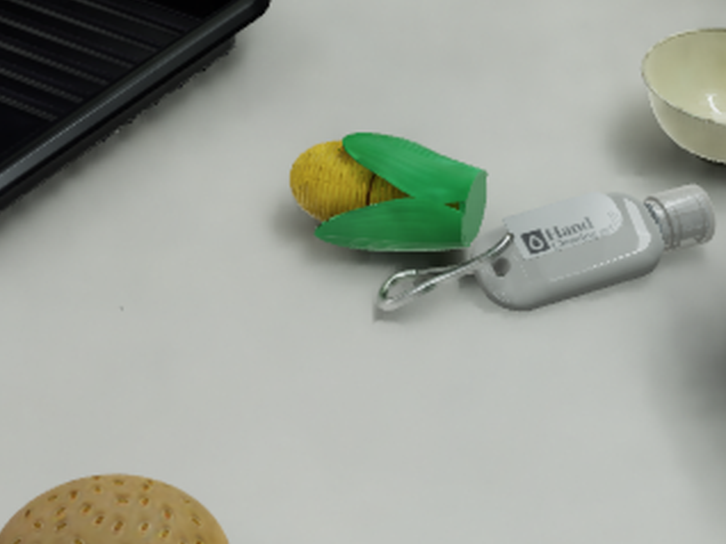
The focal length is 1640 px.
the yellow green toy food at (448, 211) camera range = 61.6 centimetres
lens-to-spot at (430, 206) distance = 61.6 centimetres
distance camera to the spot at (681, 282) = 63.2 centimetres
the spot at (199, 17) vs the spot at (402, 412) nearer = the spot at (402, 412)
the spot at (327, 341) distance from viewpoint = 60.2 centimetres
line length the spot at (402, 412) to the yellow green toy food at (448, 211) = 8.6 centimetres
